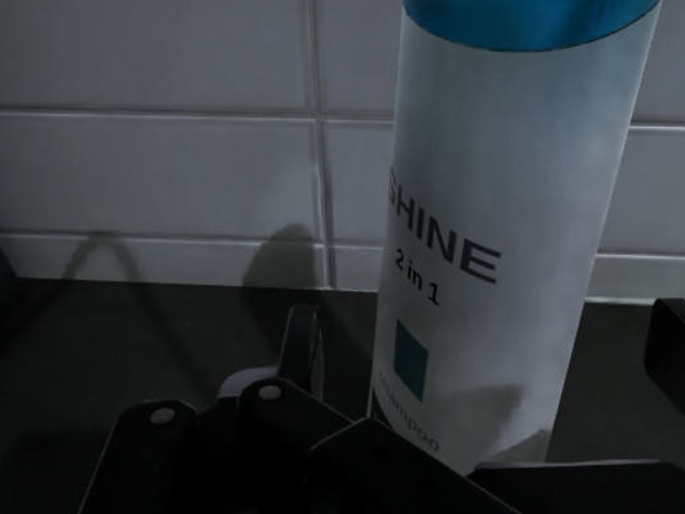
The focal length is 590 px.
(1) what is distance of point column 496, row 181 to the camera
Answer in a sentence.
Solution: From the viewpoint of this photo, point column 496, row 181 is 10.9cm away.
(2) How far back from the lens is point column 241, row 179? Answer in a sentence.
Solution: Seen from the camera, point column 241, row 179 lies at a depth of 29.4cm.
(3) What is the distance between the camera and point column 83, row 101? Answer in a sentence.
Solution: From the lens, point column 83, row 101 is about 27.2cm away.
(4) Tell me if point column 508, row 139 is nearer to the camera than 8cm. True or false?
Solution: false
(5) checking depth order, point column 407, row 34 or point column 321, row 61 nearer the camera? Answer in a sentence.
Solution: Between point column 321, row 61 and point column 407, row 34, the nearer to the camera turns out to be point column 407, row 34.
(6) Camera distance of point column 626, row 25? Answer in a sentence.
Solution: Relative to the camera, point column 626, row 25 sits at a depth of 9.0cm.
